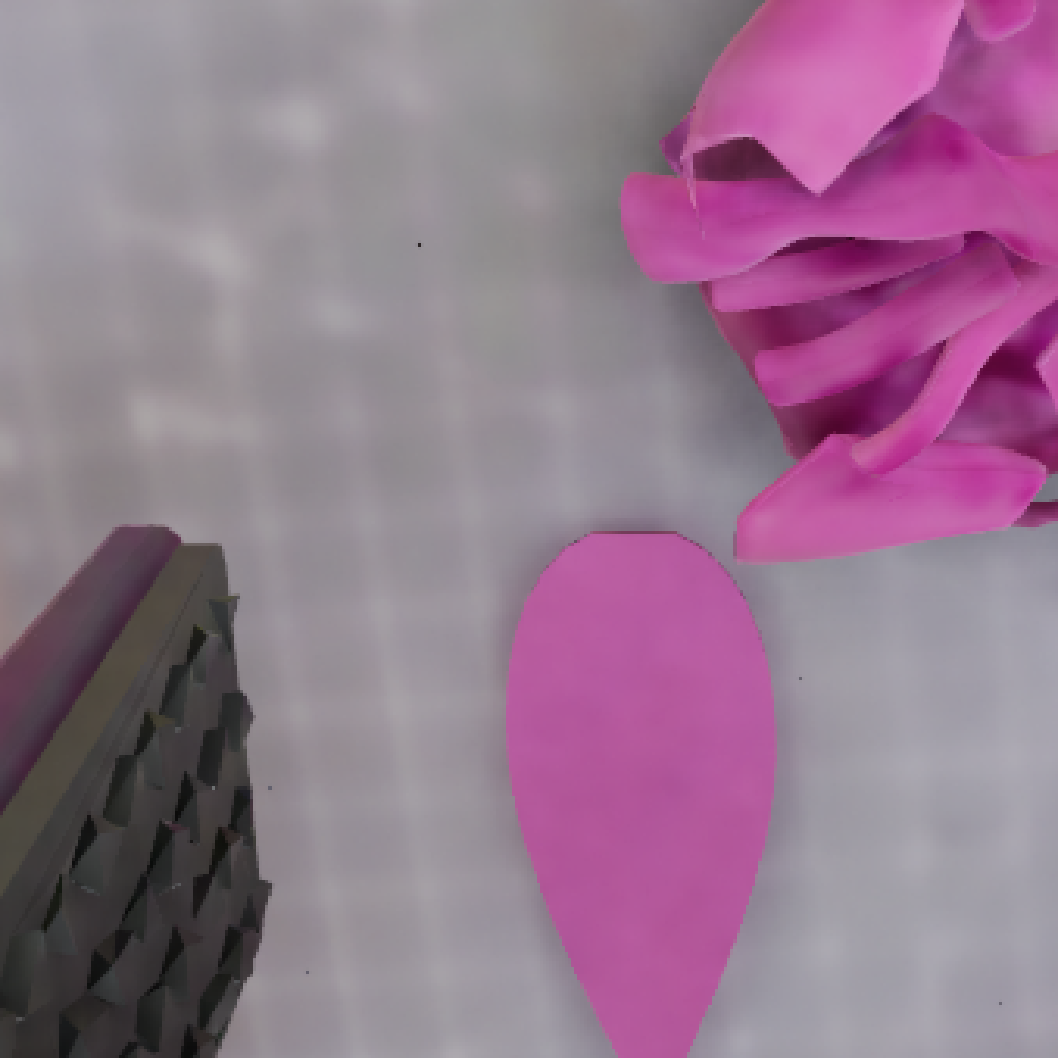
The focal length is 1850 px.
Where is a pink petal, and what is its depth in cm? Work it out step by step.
Pixel: (663, 766)
Edge pixels: (518, 822), (767, 822)
Size in the image = 767 - 518 = 249 px
True size ≈ 2.5 cm
Depth = focal length * true size / size in the image = 1850 * 2.5 / 249 = 18.6 cm
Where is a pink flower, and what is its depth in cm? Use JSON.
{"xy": [1006, 104], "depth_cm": 13.6}
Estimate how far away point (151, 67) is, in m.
0.168
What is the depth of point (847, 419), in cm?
15.3
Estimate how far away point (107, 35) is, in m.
0.167
